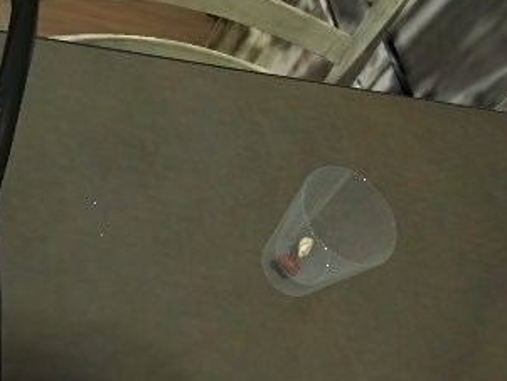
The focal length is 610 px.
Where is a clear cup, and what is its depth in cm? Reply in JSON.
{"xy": [325, 252], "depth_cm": 38.0}
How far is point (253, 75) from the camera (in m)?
0.543
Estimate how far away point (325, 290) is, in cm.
47.3
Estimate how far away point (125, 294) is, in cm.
38.3
